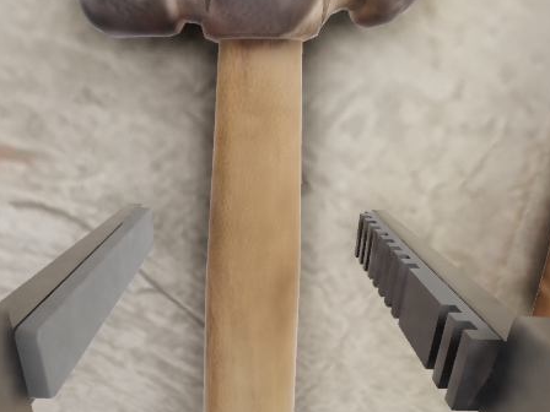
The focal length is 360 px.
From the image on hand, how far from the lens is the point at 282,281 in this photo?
103 mm

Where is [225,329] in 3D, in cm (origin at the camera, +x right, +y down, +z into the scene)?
(-1.5, 3.7, 10.6)

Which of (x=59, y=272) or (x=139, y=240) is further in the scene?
(x=139, y=240)

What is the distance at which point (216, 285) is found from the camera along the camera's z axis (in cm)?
10.3

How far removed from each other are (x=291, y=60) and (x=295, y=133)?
0.055ft

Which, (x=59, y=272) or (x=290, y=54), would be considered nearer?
(x=59, y=272)

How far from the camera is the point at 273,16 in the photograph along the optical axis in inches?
3.17

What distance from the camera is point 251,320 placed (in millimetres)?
104

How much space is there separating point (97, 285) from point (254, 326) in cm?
5.5

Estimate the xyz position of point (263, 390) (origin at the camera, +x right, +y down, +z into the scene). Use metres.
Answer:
(-0.004, 0.059, 0.112)

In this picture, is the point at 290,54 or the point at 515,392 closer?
the point at 515,392

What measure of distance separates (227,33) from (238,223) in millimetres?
46

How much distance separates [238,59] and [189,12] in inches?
0.62

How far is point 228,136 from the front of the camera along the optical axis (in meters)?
0.092

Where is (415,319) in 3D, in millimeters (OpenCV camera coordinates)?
(24, 20, 62)

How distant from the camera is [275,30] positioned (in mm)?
82

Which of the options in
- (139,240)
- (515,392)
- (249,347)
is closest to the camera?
(515,392)

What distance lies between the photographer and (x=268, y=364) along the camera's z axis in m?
0.109

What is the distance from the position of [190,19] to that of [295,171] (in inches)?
1.76

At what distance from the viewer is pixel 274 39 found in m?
0.086

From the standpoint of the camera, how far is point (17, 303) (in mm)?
48

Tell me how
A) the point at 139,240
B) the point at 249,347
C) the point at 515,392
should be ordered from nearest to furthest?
the point at 515,392 → the point at 139,240 → the point at 249,347
